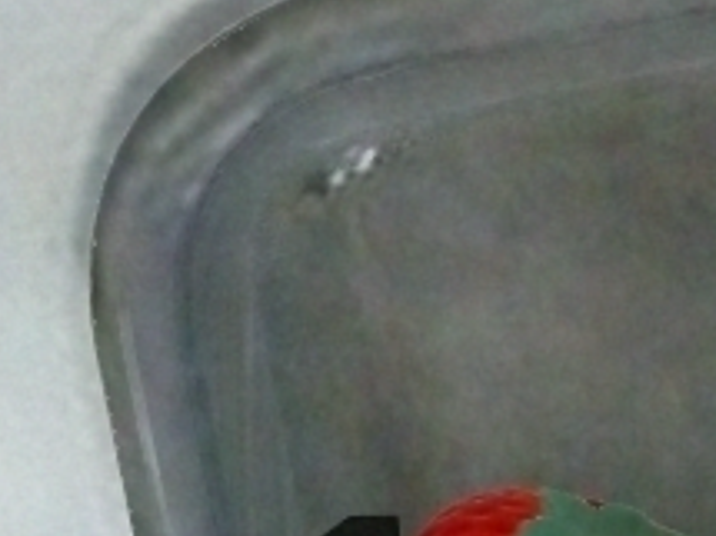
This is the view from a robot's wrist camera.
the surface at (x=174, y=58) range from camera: 15.6 centimetres.
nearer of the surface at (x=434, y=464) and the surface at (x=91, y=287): The surface at (x=91, y=287).
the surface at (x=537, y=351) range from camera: 22.5 centimetres.
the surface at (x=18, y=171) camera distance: 16.0 centimetres.
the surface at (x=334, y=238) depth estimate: 22.4 centimetres.
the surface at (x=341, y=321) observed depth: 22.6 centimetres.
